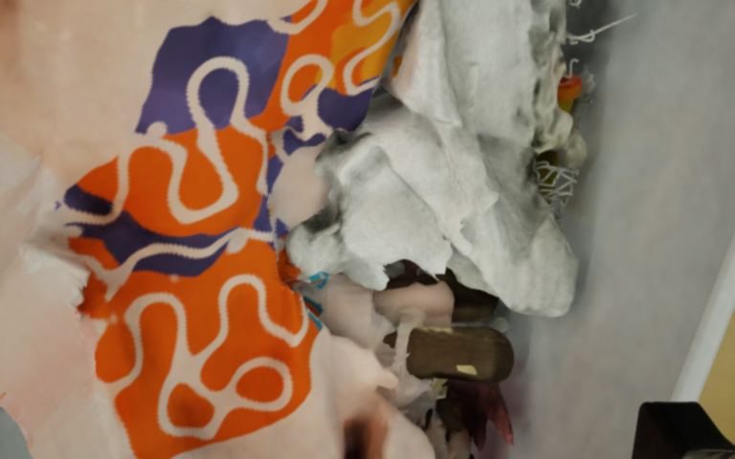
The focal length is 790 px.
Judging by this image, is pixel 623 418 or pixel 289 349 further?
pixel 289 349

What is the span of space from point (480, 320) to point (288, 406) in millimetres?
105

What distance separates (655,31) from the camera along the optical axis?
267 mm

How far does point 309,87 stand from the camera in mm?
251

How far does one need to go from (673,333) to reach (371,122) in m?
0.13

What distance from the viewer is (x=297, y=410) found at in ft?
0.90

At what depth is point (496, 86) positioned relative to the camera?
269 mm

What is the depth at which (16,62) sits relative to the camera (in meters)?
0.24

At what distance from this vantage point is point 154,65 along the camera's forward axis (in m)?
0.22

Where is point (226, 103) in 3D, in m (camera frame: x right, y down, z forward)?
(-0.042, -0.037, 0.234)

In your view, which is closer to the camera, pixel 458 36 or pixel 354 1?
pixel 354 1

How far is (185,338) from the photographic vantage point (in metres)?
0.25

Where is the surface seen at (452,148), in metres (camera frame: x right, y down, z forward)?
(0.028, -0.026, 0.260)

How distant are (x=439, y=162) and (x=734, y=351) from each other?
0.665 ft

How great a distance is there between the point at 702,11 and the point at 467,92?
74mm

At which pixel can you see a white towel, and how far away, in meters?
[445, 78], 0.250 meters

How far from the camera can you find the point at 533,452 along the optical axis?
0.983ft

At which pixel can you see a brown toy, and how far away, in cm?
(494, 357), 31.4 cm

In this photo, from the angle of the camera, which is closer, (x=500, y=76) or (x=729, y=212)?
(x=729, y=212)
